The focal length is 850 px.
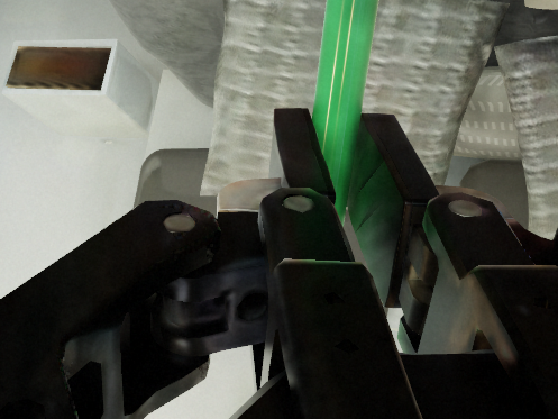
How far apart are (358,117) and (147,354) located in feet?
0.210

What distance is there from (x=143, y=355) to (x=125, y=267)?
24mm

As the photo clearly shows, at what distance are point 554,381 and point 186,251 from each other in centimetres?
4.9

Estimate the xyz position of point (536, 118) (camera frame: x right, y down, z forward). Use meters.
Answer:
(0.392, -0.138, 1.367)

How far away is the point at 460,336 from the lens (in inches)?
4.52

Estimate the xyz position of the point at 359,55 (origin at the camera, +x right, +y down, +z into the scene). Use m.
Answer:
(0.014, -0.027, 0.156)

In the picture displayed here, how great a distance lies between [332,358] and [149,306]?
0.050m

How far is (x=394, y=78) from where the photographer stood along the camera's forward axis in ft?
4.717

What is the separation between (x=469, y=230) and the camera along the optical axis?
0.415 ft

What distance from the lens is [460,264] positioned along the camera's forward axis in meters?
0.118

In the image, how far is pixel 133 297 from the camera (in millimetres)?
109

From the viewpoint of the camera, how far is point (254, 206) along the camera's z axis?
0.454 ft

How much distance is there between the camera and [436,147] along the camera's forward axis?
153.0cm

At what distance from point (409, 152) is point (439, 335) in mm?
42

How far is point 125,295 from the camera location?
0.350ft

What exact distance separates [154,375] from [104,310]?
2.6 cm

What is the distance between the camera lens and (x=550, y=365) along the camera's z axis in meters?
0.094

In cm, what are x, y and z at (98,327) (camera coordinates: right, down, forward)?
(-2.2, 1.5, 10.3)
